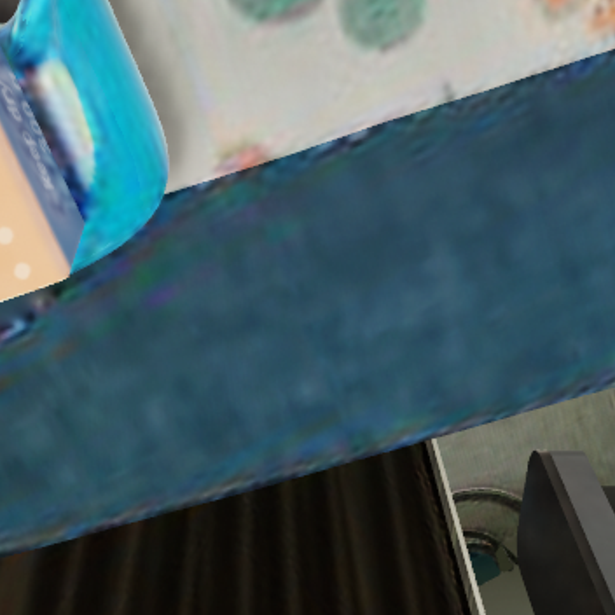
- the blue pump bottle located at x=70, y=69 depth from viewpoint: 346 mm.
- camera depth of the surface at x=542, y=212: 445 mm.
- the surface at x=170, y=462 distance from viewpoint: 493 mm.
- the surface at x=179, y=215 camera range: 437 mm.
